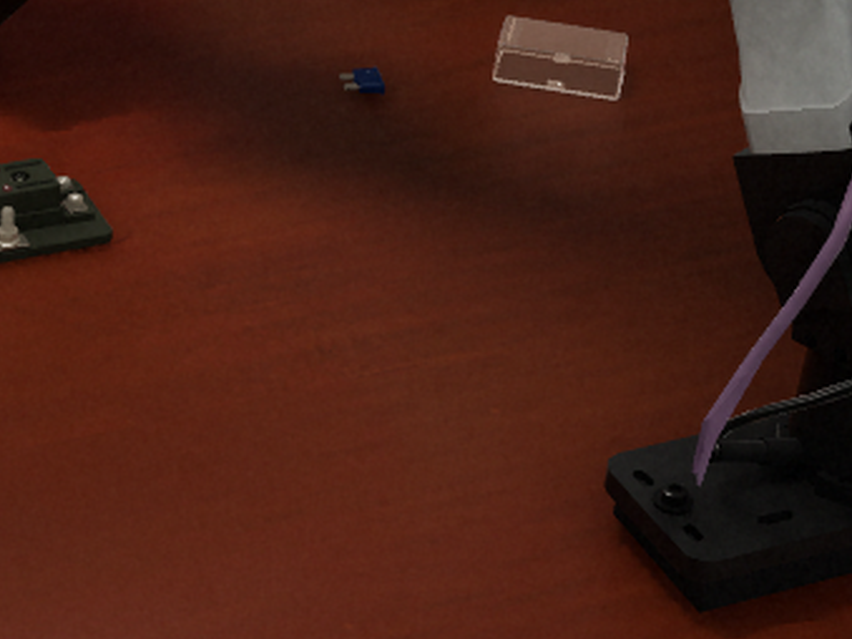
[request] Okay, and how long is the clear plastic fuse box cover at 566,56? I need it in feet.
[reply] 0.2ft or so.
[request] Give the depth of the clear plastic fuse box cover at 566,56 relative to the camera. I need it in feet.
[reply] The camera is 4.4ft from the clear plastic fuse box cover at 566,56.
